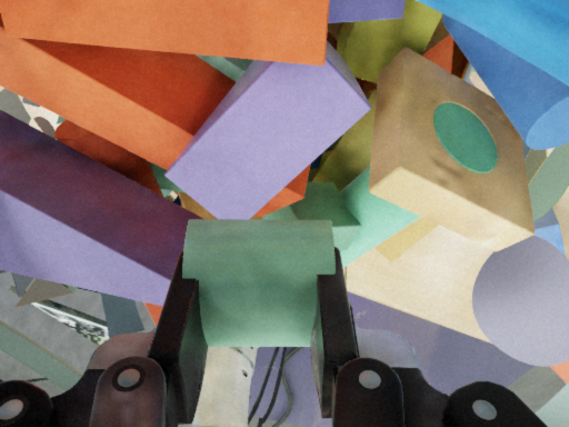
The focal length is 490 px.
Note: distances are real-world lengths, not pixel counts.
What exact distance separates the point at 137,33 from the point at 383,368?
11.8 cm

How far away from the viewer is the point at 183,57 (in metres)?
0.201

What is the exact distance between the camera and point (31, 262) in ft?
0.739

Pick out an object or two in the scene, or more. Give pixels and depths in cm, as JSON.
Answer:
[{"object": "light purple block", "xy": [232, 179], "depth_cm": 18.6}, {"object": "holed square block", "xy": [407, 162], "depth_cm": 19.0}, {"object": "small green half round block", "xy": [267, 262], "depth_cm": 11.4}]

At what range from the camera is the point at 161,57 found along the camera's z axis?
194 millimetres

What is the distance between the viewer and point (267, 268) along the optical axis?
0.374 ft

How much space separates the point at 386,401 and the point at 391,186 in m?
0.125

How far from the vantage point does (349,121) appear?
176 mm

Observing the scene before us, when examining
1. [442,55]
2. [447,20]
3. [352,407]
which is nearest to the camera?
[352,407]

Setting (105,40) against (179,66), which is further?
(179,66)

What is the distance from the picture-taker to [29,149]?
0.703ft

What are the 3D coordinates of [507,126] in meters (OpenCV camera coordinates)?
(0.108, -0.042, 0.236)

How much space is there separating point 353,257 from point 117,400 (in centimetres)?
21.3

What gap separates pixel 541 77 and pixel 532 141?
2.5cm

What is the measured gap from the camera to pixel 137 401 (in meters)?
0.083

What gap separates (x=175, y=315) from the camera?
103mm

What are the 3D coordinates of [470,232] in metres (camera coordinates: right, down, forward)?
(0.082, 0.009, 0.215)

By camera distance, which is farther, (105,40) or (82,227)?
(82,227)
